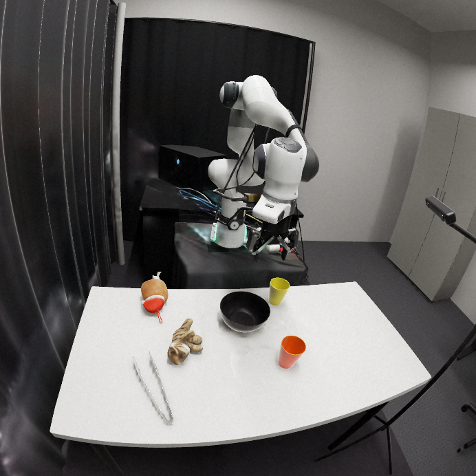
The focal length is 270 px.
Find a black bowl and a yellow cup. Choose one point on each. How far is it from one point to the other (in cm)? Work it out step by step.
Black bowl: at (248, 309), depth ≈ 94.5 cm
Yellow cup: at (276, 294), depth ≈ 95.4 cm
Gap across the image ≈ 11.4 cm
Depth gap = 95.4 - 94.5 = 0.9 cm
Distance = sqrt(gap across the image^2 + depth gap^2) = sqrt(11.4^2 + 0.9^2) = 11.4 cm
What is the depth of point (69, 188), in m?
1.27
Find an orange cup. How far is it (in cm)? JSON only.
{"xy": [291, 347], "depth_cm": 75.0}
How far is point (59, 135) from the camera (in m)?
1.01
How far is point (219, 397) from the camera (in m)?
0.63
